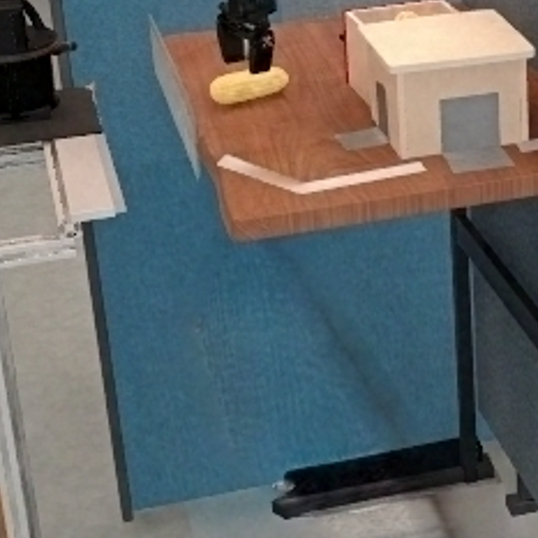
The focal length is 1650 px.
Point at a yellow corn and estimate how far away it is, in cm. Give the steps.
Location: (227, 93)
Edges: (210, 92), (288, 76)
Size in pixels = sqrt((288 - 210)**2 + (92 - 76)**2) = 80 px
Actual size ~ 9.3 cm
Distance = focal length * actual size / size in pixels = 1650 * 9.3 / 80 = 191.8 cm
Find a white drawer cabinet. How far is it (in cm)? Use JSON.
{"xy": [412, 65], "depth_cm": 161.1}
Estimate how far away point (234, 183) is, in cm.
161.1
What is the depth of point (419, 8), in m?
1.86
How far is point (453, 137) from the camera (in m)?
1.66
